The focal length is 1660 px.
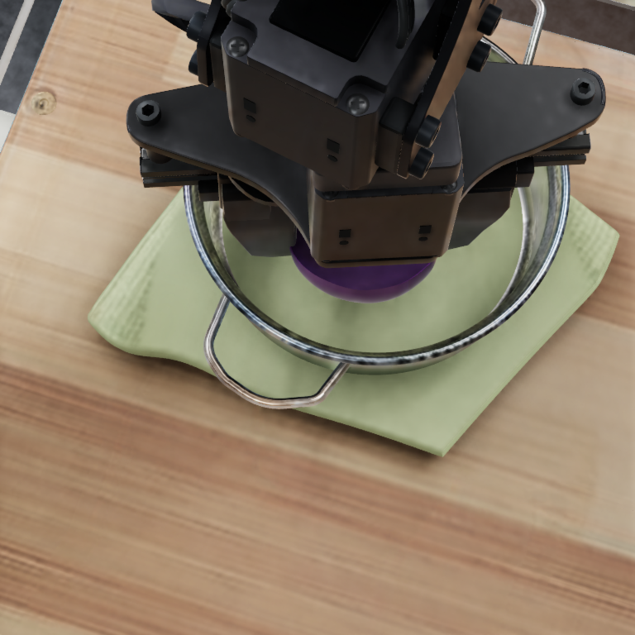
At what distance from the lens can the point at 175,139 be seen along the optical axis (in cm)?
34.6

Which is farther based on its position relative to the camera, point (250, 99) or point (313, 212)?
point (313, 212)

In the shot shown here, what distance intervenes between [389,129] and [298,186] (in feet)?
0.234

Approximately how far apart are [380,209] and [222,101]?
2.15 inches

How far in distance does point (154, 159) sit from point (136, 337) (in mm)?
75

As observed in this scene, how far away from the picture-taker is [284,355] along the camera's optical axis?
42.3 cm

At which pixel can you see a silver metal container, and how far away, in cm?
[541,227], 41.6 cm

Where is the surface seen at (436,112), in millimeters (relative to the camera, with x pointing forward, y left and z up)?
(284, -20, 35)

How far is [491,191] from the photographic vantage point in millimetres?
363

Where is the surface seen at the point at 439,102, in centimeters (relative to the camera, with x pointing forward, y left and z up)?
(28.1, -2.1, 3.6)

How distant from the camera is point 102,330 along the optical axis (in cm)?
42.5

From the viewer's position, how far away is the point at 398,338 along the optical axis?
1.393 feet

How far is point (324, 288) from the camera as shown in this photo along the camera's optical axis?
1.293 ft

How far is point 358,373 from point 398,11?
0.529 feet

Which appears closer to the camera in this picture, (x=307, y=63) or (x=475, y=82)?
(x=307, y=63)

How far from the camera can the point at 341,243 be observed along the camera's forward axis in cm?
32.9

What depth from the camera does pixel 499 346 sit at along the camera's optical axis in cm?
42.4

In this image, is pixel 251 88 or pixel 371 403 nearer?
pixel 251 88
